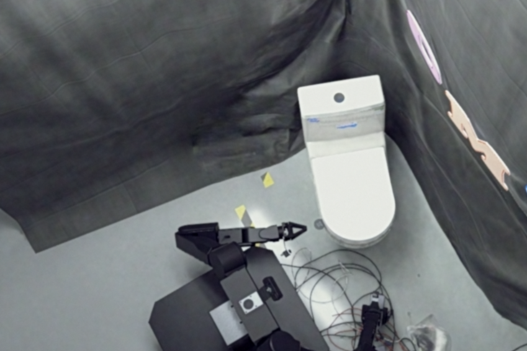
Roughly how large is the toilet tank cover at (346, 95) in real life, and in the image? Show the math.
Actual span ≈ 34.0 cm
Endpoints: (299, 104), (382, 90)
Span in pixels = √((382 - 299)² + (104 - 90)²) = 84 px
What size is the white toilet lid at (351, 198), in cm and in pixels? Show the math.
Actual span ≈ 39.5 cm
Endpoints: (344, 153), (359, 243)
Span in pixels = √((359 - 344)² + (243 - 153)²) = 91 px
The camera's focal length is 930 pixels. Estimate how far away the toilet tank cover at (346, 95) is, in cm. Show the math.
Distance from the camera = focal length × actual span / span in pixels = 930 × 34.0 / 84 = 376.4 cm
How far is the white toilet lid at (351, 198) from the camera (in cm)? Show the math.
Distance from the camera = focal length × actual span / span in pixels = 930 × 39.5 / 91 = 403.7 cm
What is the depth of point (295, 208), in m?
4.346
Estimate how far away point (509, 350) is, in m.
4.089
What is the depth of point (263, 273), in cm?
399.1
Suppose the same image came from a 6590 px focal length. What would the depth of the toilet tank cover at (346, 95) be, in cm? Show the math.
Distance from the camera = focal length × actual span / span in pixels = 6590 × 34.0 / 84 = 2667.4 cm
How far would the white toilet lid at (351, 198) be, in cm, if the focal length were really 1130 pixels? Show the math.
Distance from the camera = focal length × actual span / span in pixels = 1130 × 39.5 / 91 = 490.5 cm
